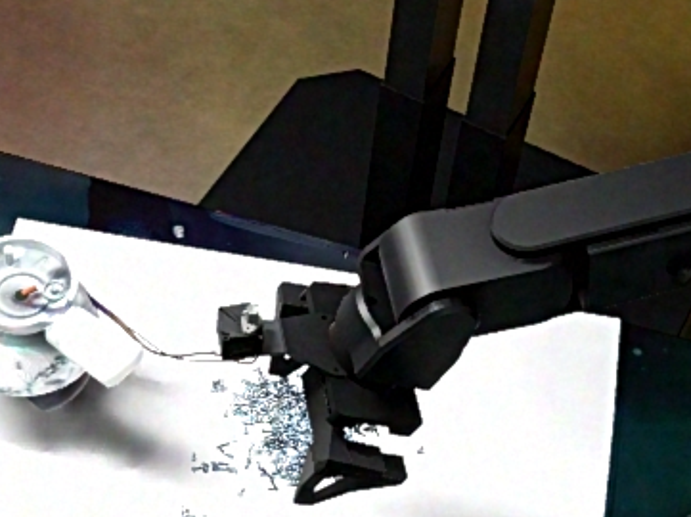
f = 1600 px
What depth does the camera see the spot at pixel [383, 200] at? Give it in m. Leave out the unit.
1.80
How do the spot at pixel [328, 311] and the spot at pixel [148, 475] compare, which is closer to the camera?
spot at pixel [328, 311]
how far away is the white round plastic housing @ [29, 270] from the camera in this shot
Give it in m. Leave out the unit.
1.17
If I'm looking through this camera, how far away is the spot at pixel [552, 326]? Give it in m. Leave out the unit.
1.32
The spot at pixel [334, 123] is how far from the camera? Give it in m. Leave out the unit.
2.12
